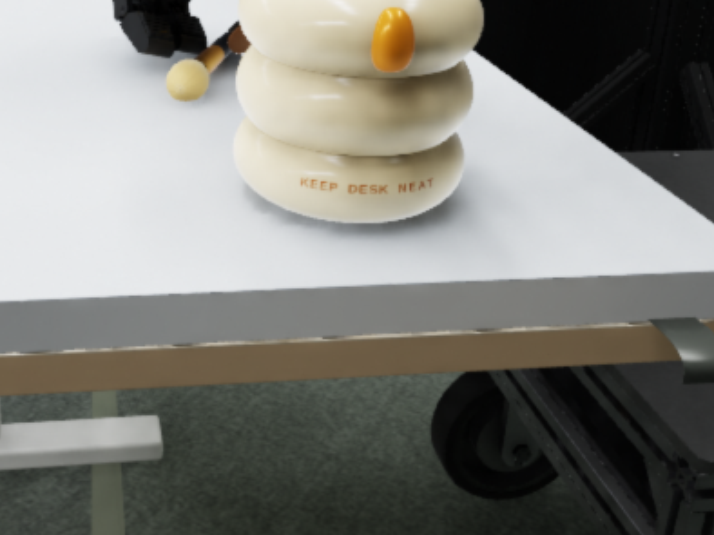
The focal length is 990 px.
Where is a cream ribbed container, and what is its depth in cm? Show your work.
Location: (368, 71)
Opposite edges: (235, 86), (472, 93)
Apparent size = √((472 - 235)² + (93 - 86)²) = 237 px
Physical size ≈ 10.1 cm
Depth = focal length × physical size / apparent size = 990 × 10.1 / 237 = 42.2 cm
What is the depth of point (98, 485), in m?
1.202
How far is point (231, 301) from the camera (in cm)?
37.0
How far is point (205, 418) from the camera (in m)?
1.333
